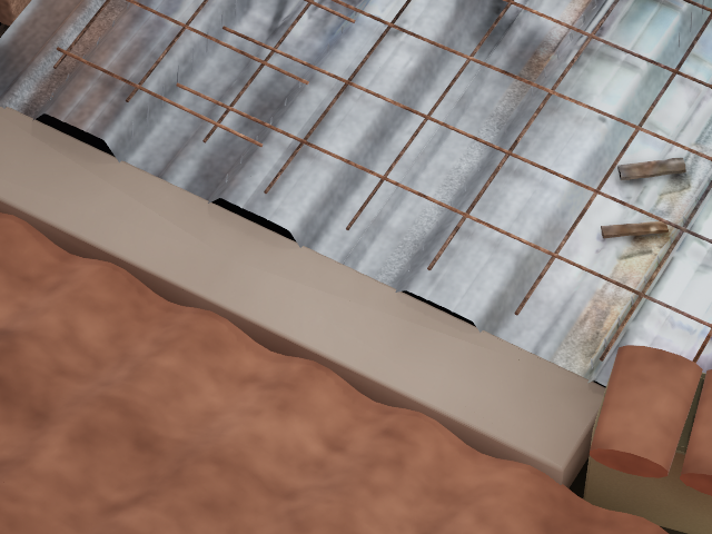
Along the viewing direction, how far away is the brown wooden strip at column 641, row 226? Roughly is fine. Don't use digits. four hundred forty centimetres
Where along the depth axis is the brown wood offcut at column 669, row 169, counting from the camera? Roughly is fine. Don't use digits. four hundred forty-seven centimetres
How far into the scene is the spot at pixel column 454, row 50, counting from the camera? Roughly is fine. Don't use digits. four hundred fifty-three centimetres
